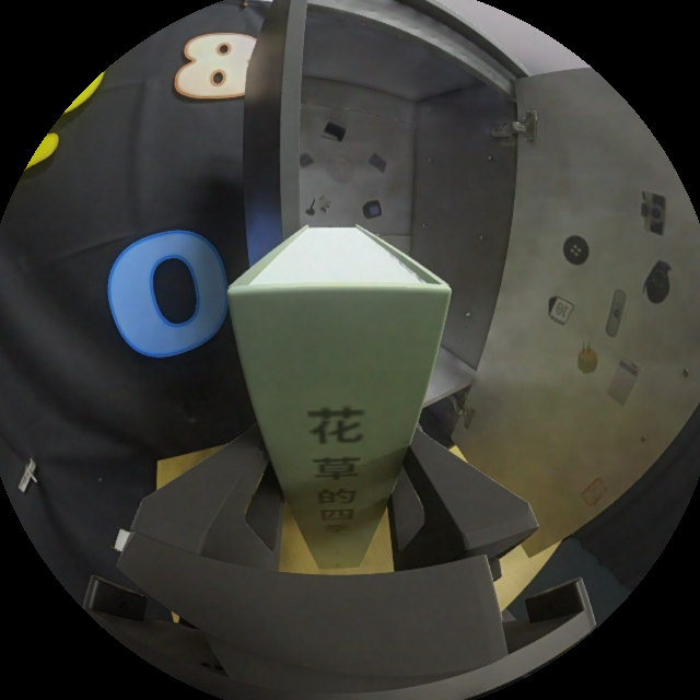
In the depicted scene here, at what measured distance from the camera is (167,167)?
13.88 inches

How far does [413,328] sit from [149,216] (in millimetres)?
625

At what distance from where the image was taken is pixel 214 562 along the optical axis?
0.092ft

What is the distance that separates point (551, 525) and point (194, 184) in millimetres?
969

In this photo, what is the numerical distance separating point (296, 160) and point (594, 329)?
376mm

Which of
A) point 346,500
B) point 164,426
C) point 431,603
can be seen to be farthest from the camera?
point 164,426

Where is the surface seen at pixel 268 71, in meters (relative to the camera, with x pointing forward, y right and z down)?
(0.133, -0.079, -0.270)

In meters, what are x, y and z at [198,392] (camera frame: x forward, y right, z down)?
(0.639, -0.433, 0.120)

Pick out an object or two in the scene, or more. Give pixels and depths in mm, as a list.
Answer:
- green book [321, 358]: 49 mm

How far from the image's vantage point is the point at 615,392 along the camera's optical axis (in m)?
0.192

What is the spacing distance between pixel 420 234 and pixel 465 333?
254 mm

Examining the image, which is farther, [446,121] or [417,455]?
[446,121]

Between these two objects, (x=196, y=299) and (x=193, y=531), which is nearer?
(x=193, y=531)

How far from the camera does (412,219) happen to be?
0.557 m

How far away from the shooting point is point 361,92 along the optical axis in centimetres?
34.3

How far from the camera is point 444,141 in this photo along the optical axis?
1.268ft

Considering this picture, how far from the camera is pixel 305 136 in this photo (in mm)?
366

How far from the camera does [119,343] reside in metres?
0.462
